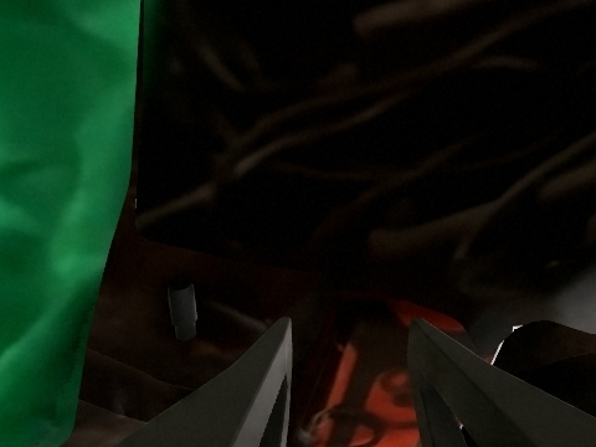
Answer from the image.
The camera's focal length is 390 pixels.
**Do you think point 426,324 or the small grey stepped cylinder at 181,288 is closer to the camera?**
point 426,324

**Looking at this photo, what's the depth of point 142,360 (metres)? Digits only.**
0.224

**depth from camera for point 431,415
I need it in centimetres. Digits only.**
8.9

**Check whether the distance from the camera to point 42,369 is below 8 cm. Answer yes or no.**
no

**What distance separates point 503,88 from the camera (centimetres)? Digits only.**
10.8

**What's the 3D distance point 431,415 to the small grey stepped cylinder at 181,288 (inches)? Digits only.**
5.4

